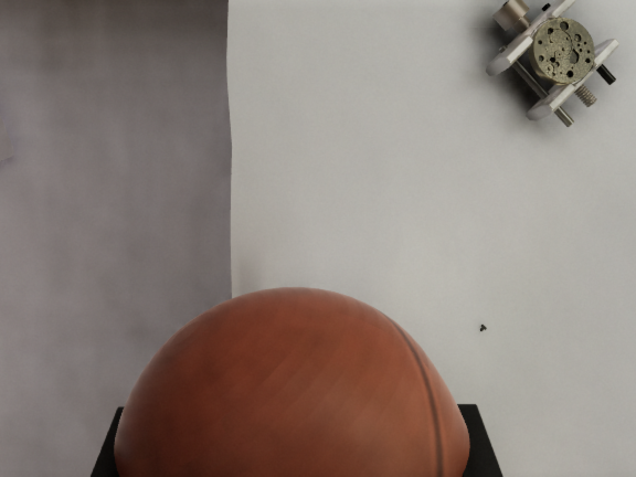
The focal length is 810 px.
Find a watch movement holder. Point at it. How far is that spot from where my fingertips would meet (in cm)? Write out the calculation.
Where the fingertips would meet: pixel (297, 444), depth ~ 15.5 cm
Watch movement holder: pixel (564, 66), depth ~ 20.1 cm
Forward = object depth - fingertip depth = 20.1 - 15.5 = 4.6 cm
Right of the fingertips ~ 6.7 cm
Down from the fingertips ~ -8.2 cm
Total distance = sqrt(forward**2 + right**2 + down**2) = sqrt(4.6**2 + 6.7**2 + (-8.2)**2) = 11.5 cm
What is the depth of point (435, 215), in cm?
20.7
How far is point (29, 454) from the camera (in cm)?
35.9
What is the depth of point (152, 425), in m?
0.123
